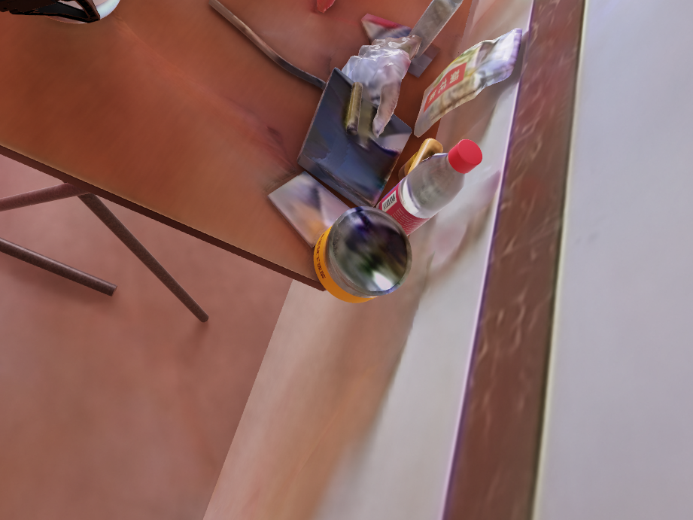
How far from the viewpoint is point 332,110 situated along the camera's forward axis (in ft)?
2.158

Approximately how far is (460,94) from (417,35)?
153 millimetres

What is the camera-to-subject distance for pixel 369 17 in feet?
2.527

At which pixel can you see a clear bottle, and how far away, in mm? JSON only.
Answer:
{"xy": [422, 197], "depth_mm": 565}

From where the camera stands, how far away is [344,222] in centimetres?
57.0

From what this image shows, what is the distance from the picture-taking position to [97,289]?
1177 millimetres

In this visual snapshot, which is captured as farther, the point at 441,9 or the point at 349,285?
the point at 441,9

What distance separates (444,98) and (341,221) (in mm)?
220

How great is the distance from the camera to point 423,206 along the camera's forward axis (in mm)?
576

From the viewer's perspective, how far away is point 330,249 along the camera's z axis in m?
0.550

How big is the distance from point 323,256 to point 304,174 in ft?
0.393

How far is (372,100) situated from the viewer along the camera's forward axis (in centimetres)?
68.4

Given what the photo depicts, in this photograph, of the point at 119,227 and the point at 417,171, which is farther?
the point at 119,227

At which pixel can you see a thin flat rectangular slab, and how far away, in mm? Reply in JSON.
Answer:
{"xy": [304, 211], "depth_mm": 614}

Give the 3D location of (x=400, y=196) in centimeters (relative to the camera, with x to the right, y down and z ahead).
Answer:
(6.1, -7.1, 59.3)

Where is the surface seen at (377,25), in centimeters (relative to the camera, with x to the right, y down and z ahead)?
(4.5, -34.4, 77.1)

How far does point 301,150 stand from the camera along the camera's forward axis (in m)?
0.629

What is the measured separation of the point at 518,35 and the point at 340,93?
22.4 centimetres

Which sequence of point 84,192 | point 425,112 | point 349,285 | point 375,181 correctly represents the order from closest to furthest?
point 349,285 → point 375,181 → point 425,112 → point 84,192

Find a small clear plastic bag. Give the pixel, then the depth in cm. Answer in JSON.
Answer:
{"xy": [382, 69], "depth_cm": 67.1}
